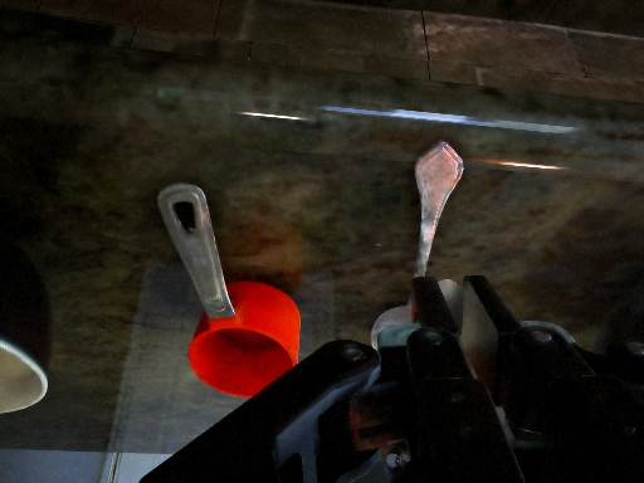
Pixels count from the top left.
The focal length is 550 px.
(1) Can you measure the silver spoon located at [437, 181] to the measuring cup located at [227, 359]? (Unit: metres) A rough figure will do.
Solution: approx. 0.15 metres
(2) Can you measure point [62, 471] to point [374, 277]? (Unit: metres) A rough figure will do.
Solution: approx. 1.25 metres
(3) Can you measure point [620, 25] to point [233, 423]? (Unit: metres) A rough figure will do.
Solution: approx. 0.36 metres
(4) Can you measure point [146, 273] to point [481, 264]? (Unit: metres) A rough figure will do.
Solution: approx. 0.16 metres
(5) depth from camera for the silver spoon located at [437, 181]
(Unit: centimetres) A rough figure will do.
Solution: approx. 21 centimetres
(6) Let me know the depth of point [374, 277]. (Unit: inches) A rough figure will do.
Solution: approx. 11 inches
